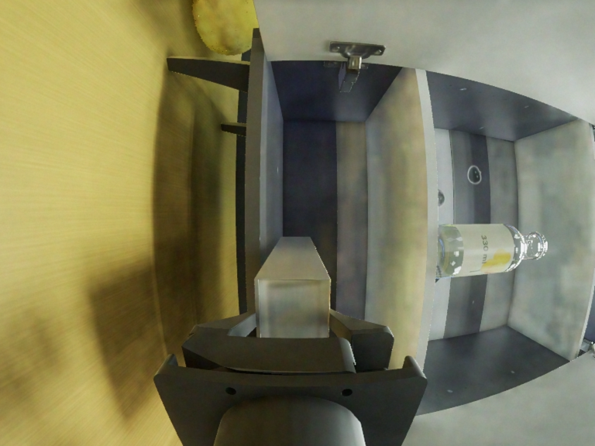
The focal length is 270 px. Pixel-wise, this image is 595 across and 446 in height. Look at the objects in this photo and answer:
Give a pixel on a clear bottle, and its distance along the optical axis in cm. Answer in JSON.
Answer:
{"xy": [482, 242], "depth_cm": 26.1}

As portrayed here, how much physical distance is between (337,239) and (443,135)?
14.32 inches

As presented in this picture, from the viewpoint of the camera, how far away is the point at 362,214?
570mm

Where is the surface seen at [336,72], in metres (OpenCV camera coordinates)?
(0.057, -0.221, 0.349)

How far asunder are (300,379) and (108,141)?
0.808 feet

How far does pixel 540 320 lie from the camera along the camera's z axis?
0.441 meters

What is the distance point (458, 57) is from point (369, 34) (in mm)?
115

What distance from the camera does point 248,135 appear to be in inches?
10.47

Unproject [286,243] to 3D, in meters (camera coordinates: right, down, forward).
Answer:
(-0.014, 0.026, 0.333)

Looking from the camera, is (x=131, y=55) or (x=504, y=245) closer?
(x=131, y=55)

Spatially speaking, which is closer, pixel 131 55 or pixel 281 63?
pixel 131 55

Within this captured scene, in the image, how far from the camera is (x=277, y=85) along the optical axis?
0.395m

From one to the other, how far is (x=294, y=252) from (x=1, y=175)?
249 millimetres

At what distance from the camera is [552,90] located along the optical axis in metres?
0.233

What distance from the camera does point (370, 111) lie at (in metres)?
0.500

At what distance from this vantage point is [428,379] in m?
0.411

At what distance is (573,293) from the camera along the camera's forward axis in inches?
13.64

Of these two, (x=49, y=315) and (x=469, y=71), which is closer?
(x=49, y=315)
